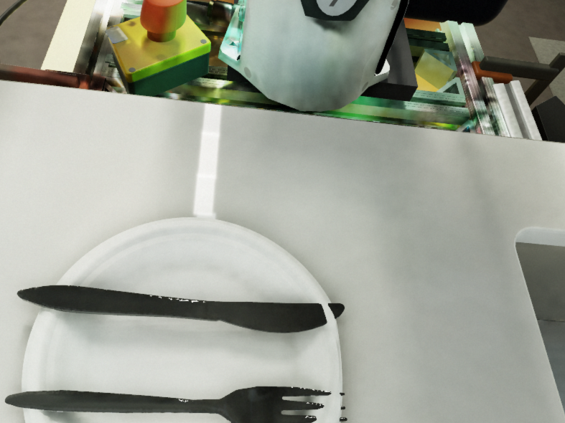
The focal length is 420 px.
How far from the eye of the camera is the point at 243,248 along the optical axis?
23.2 cm

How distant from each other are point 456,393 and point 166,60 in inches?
15.06

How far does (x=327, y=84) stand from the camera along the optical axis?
1.400 ft

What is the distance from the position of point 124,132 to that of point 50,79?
0.231 metres

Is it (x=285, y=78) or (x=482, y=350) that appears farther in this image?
(x=285, y=78)

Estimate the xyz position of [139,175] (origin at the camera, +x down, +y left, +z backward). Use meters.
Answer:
(-0.022, 0.090, -0.260)

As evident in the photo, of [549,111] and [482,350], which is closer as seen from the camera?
[482,350]

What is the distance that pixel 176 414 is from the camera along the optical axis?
0.607 feet

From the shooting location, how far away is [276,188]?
0.274 meters

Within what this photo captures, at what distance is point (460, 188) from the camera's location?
302 mm

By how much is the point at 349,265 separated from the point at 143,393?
13.4cm

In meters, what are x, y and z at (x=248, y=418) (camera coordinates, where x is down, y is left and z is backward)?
(0.093, 0.016, -0.180)

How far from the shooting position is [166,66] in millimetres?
435

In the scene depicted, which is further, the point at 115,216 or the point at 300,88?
the point at 300,88

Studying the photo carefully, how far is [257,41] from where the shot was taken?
1.390ft

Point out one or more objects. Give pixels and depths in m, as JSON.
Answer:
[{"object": "black knife", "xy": [78, 295], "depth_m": 0.192}, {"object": "black fork", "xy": [246, 409], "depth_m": 0.182}]

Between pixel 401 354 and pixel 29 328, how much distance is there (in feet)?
0.636

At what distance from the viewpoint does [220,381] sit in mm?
198
